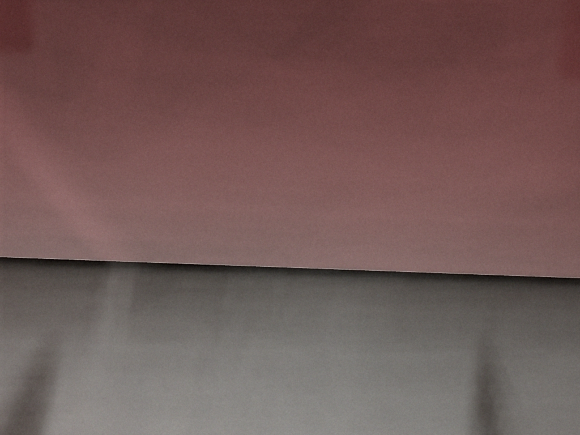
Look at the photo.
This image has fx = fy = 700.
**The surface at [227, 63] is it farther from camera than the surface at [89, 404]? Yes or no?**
no

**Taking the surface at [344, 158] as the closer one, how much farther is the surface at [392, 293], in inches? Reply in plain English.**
Relative to the camera, the surface at [392, 293] is deeper than the surface at [344, 158] by 1.8 inches.

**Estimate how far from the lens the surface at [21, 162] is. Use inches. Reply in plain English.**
In this image, the depth of the surface at [21, 162] is roughly 3.6 inches.

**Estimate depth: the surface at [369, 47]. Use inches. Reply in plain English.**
The surface at [369, 47] appears at a camera distance of 2.6 inches.

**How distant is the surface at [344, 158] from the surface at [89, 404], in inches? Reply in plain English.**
Measured in 3D, the distance from the surface at [89, 404] to the surface at [344, 158] is 2.7 inches.

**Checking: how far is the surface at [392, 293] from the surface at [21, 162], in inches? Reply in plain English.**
The straight-line distance between the surface at [392, 293] and the surface at [21, 162] is 2.8 inches.

